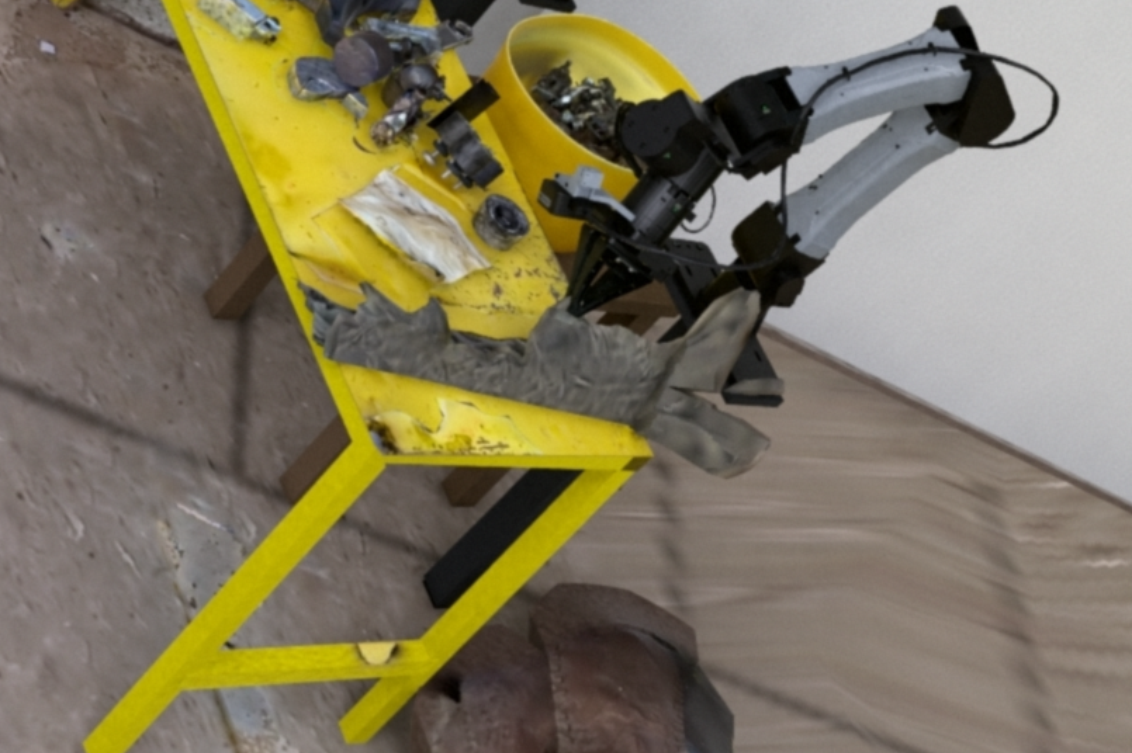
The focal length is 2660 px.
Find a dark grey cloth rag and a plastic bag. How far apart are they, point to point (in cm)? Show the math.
Dark grey cloth rag: at (568, 365), depth ≈ 251.5 cm
Plastic bag: at (405, 232), depth ≈ 254.2 cm
Difference in the image plane ≈ 20.2 cm
Depth difference = 254.2 − 251.5 = 2.7 cm
Distance = √(difference in the image plane² + depth difference²) = √(20.2² + 2.7²) = 20.4 cm
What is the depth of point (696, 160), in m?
2.47
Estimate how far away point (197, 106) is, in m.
3.38
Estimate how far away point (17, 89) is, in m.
3.17
